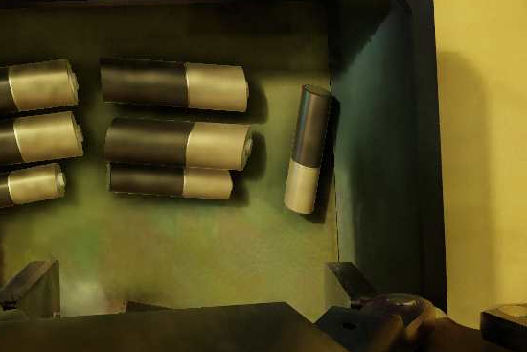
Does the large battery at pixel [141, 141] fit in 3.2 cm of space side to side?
Yep
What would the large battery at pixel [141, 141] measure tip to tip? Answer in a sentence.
My estimate is 4.9 cm.
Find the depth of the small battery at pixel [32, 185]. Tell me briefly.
Looks like 23.8 cm.
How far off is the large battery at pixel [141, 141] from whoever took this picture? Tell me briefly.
Depth: 23.3 cm.
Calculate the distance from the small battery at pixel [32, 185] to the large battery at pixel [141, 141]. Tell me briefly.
About 4.1 cm.
